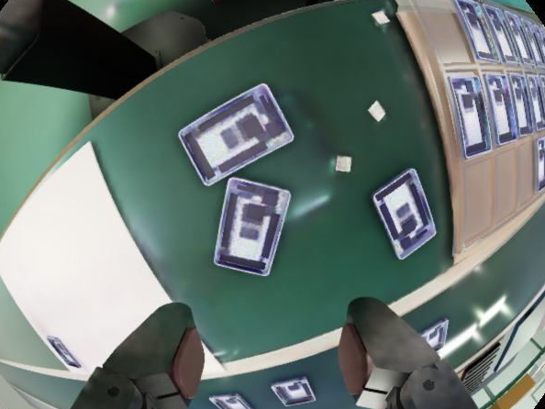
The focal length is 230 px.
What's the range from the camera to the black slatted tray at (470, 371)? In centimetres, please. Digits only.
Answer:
36.9
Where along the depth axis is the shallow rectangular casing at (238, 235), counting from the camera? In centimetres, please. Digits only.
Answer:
24.5
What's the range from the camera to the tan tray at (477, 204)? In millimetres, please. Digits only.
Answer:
229
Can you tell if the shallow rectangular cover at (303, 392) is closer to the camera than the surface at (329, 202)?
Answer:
no
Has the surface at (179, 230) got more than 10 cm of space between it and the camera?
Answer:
yes
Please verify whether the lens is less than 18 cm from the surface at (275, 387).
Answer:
no
